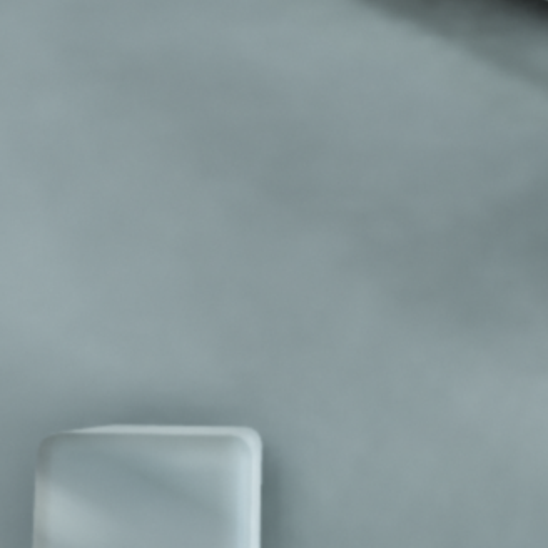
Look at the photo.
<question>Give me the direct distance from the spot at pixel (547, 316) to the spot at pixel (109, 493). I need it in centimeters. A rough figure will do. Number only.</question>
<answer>9</answer>
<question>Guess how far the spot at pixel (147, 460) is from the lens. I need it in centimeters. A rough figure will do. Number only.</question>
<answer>12</answer>
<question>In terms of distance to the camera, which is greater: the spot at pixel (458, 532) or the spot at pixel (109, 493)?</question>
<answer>spot at pixel (458, 532)</answer>
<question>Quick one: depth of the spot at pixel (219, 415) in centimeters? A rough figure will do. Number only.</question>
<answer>17</answer>
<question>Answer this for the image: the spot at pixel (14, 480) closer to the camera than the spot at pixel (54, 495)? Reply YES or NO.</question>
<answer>NO</answer>
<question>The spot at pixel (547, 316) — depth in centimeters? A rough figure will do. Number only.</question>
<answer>17</answer>
